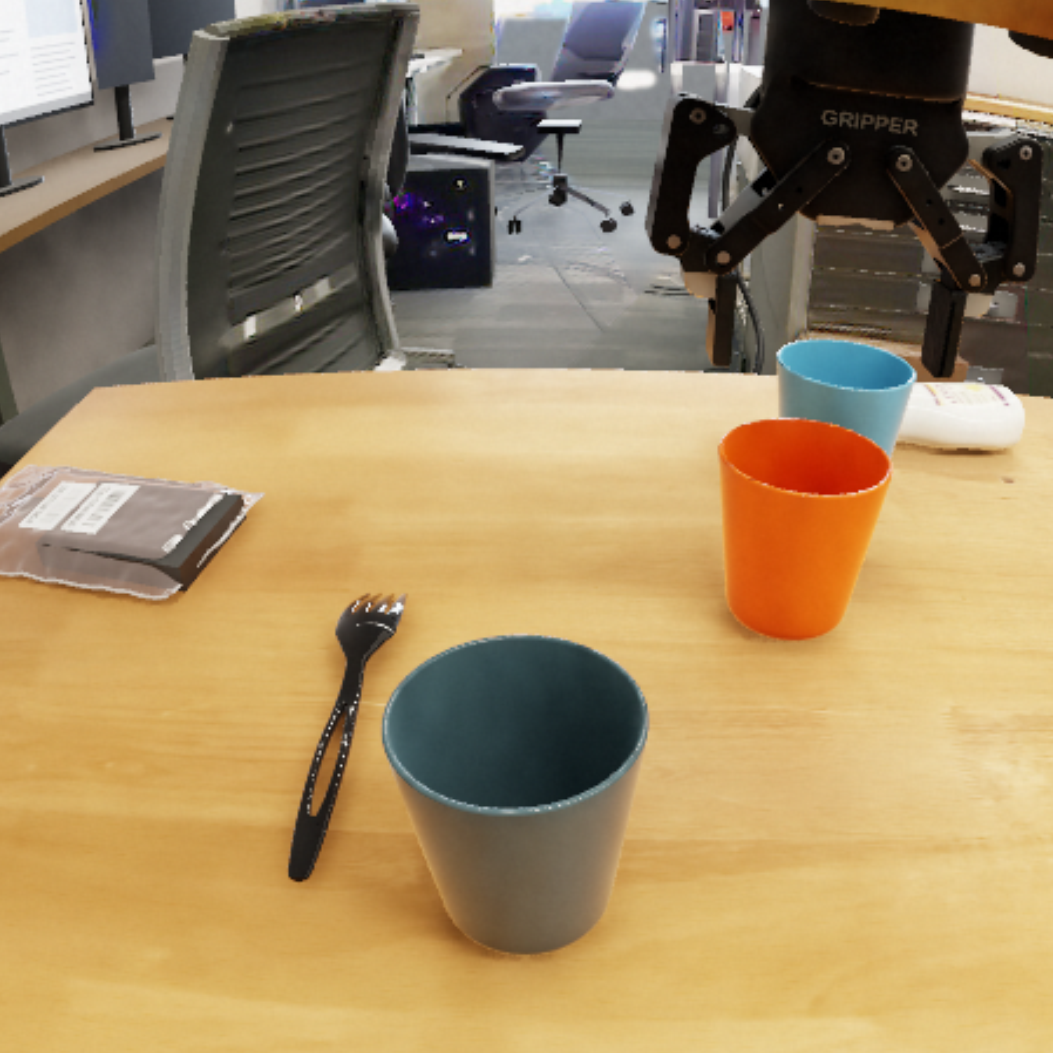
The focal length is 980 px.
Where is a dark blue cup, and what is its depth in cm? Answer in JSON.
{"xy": [538, 845], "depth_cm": 25.8}
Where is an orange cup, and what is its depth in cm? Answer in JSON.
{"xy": [784, 547], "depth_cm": 40.3}
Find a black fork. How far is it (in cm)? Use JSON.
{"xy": [350, 632], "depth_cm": 41.7}
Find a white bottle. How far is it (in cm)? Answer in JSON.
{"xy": [943, 409], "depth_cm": 59.0}
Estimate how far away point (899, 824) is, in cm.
35.9
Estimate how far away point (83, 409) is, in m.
0.657
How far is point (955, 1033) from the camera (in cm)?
28.7
